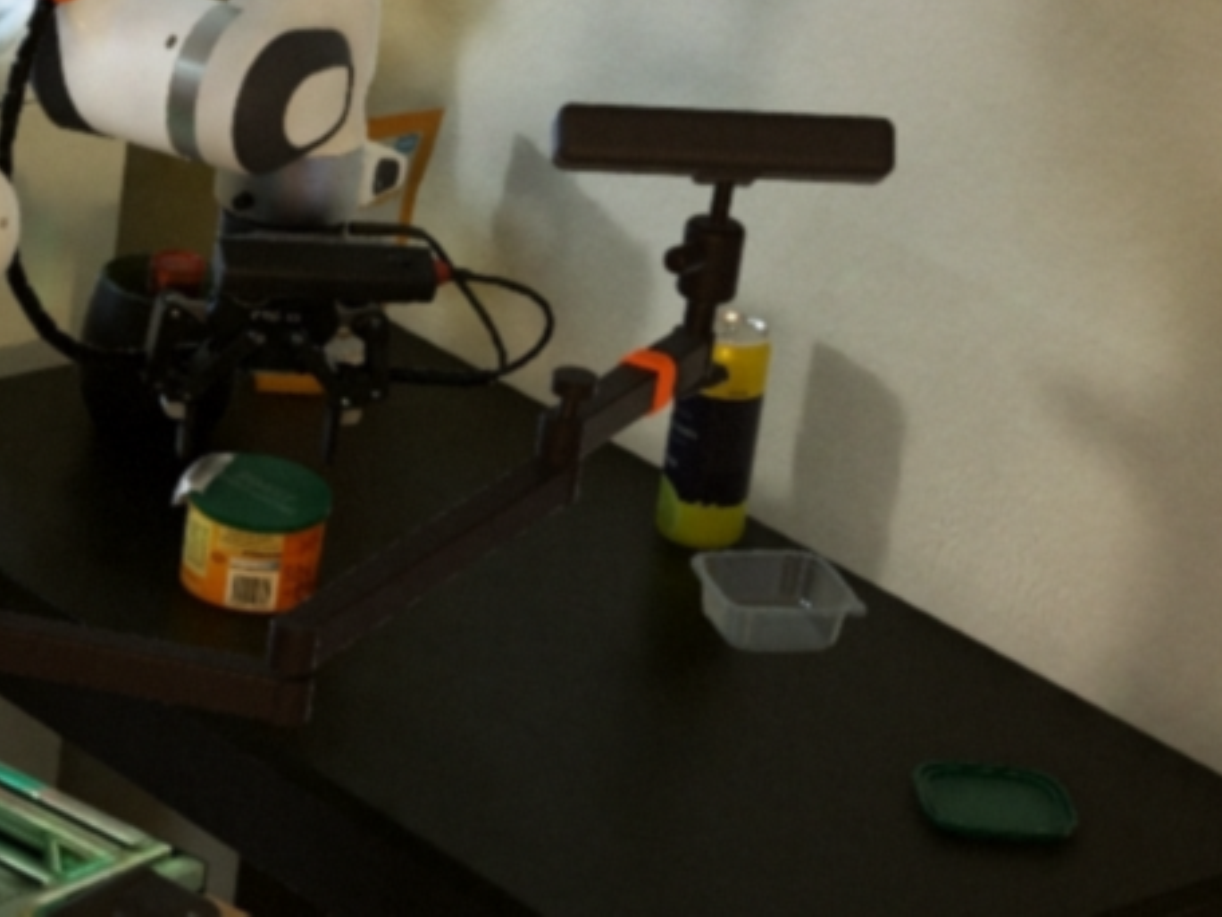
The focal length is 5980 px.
The breadth of the clear plastic container at x=767, y=585 is about 0.1 m.
The distance from the almond can at x=221, y=572 to the clear plastic container at x=767, y=585 is 0.4 m.
